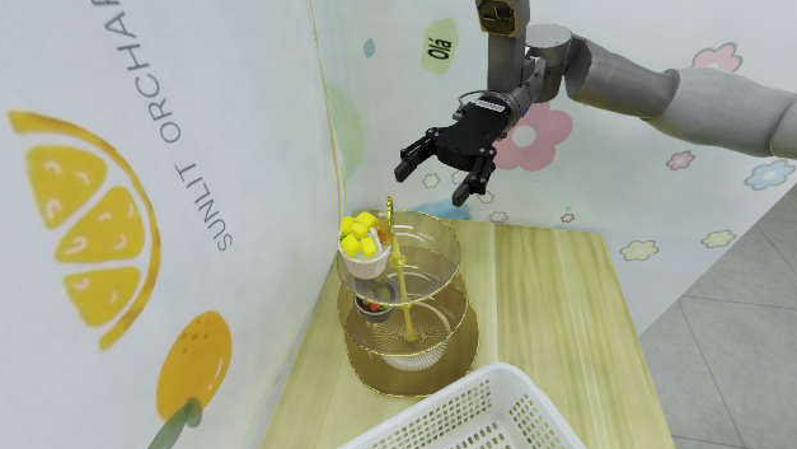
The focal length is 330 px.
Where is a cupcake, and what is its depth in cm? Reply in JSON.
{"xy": [366, 253], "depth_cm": 37.0}
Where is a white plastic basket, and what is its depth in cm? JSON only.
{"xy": [501, 388], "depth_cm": 47.2}
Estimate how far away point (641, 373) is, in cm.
54.5
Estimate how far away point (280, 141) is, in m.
0.398
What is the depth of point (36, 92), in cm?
15.4
